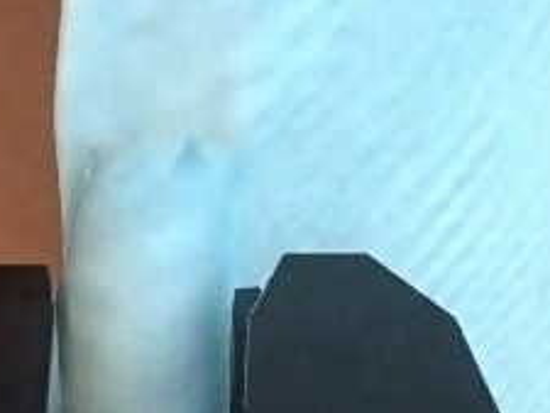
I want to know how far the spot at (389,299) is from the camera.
0.095 m
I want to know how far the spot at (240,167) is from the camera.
0.104 m
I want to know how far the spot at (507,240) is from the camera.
0.134 m
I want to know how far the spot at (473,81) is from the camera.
0.124 m
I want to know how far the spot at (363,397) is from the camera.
0.088 m
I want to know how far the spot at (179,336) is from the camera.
0.097 m
